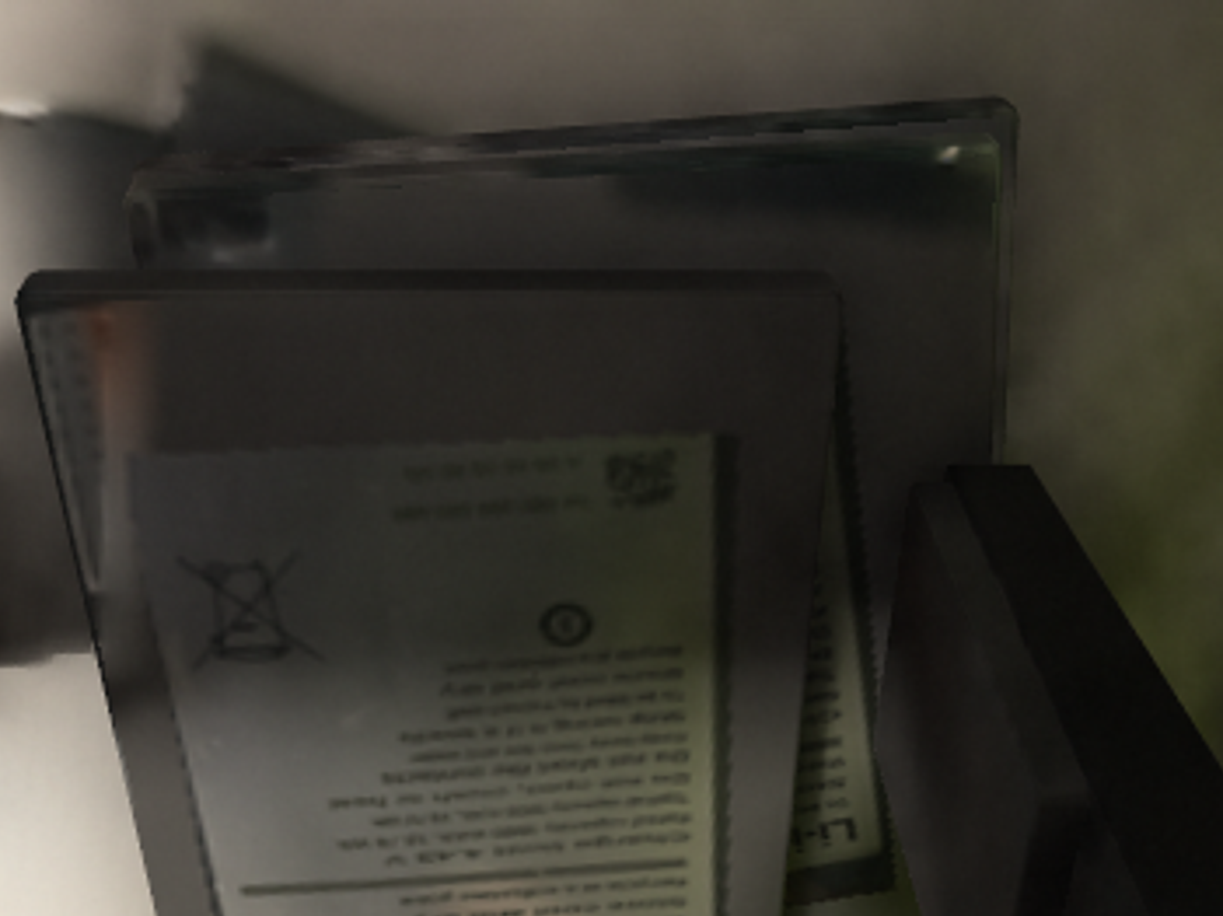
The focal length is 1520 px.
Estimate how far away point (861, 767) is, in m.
0.136
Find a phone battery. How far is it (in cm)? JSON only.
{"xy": [504, 659], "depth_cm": 12.3}
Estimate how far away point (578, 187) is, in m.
0.109
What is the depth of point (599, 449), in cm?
11.4
